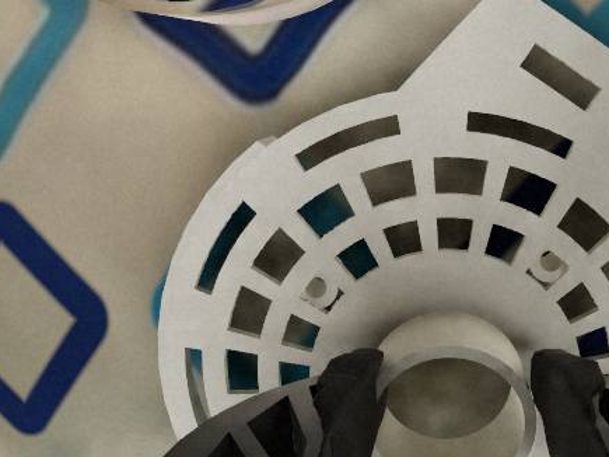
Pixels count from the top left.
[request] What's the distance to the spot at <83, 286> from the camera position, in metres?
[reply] 0.163 metres.
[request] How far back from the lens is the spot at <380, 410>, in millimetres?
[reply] 113 millimetres.
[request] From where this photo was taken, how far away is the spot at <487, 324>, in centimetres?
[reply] 12.0 centimetres.
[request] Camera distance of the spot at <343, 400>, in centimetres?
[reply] 9.2 centimetres.
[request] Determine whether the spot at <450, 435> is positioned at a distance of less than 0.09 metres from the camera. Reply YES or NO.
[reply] NO.
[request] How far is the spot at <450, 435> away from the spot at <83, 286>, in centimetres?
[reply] 9.3 centimetres.
